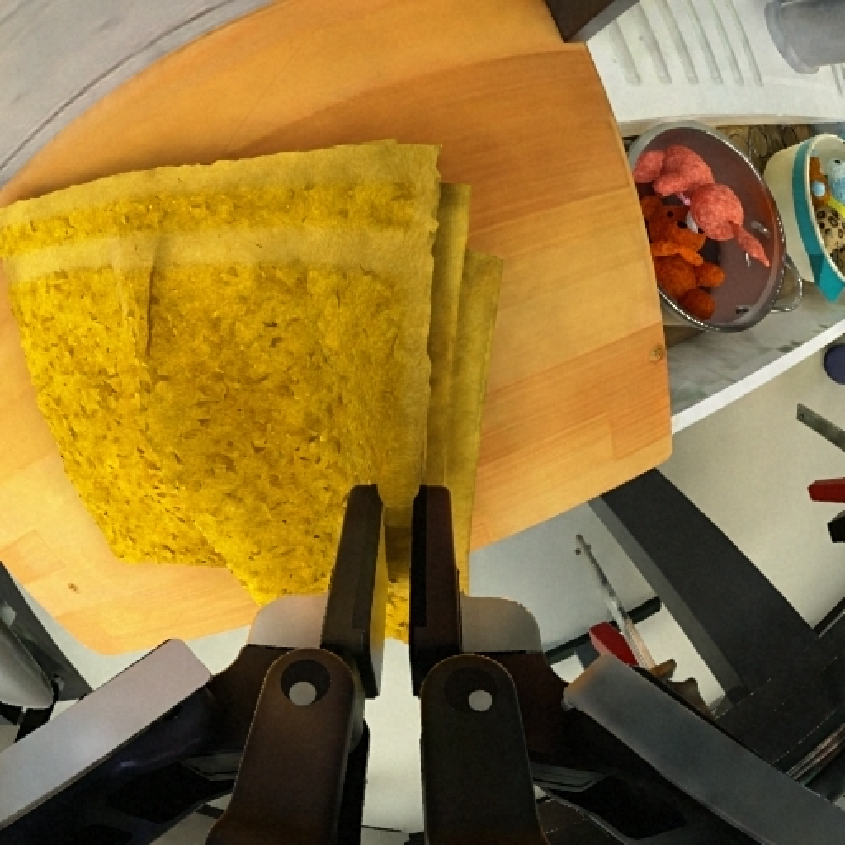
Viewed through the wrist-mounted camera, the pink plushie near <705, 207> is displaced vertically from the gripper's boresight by 78 millimeters up.
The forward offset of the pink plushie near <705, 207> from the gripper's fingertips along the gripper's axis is 139 millimeters.
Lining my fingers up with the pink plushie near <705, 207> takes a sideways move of 157 millimeters to the right.
